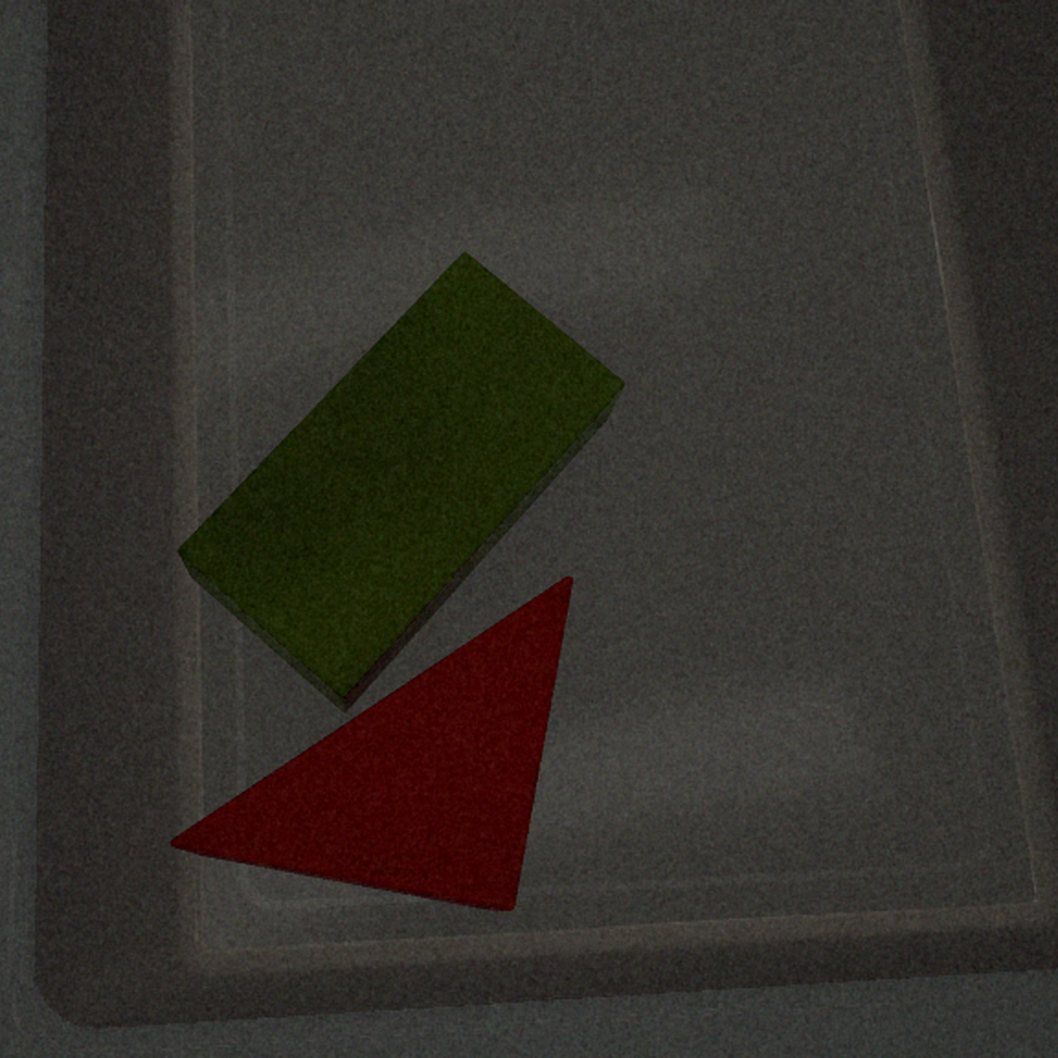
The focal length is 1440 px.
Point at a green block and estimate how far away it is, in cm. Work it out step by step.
Position in the image: (324, 583)
Opposite edges: (257, 636), (543, 316)
Span in pixels = sqrt((543 - 257)**2 + (636 - 316)**2) = 429 px
Physical span ~ 5.1 cm
Distance from the camera = focal length * physical span / span in pixels = 1440 * 5.1 / 429 = 17.1 cm
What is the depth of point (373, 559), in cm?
16.4
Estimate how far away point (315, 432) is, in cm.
16.7
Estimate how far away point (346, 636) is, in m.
0.162
